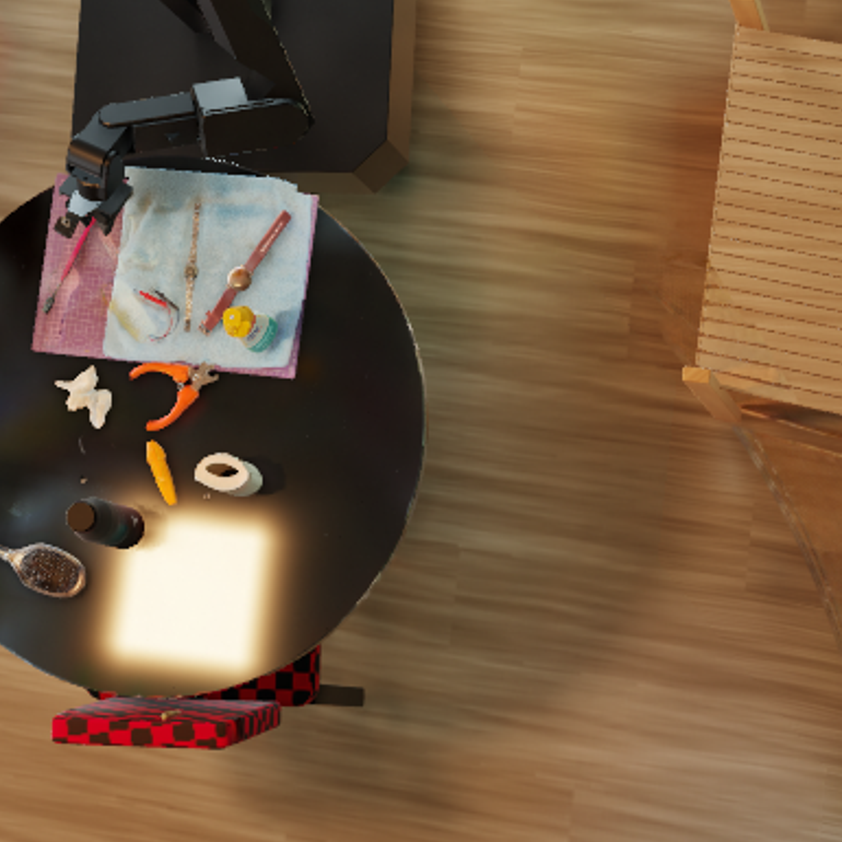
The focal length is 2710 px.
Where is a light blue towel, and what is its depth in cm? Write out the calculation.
Location: (248, 206)
Edge pixels: (200, 365), (217, 173)
Size in the image = sqrt((217 - 200)^2 + (365 - 173)^2) = 193 px
Real size: about 31.8 cm
Distance = focal length * real size / size in the image = 2710 * 31.8 / 193 = 446.5 cm
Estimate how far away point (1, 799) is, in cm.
512.1
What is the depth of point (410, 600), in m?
4.990
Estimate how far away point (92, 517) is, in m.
4.155
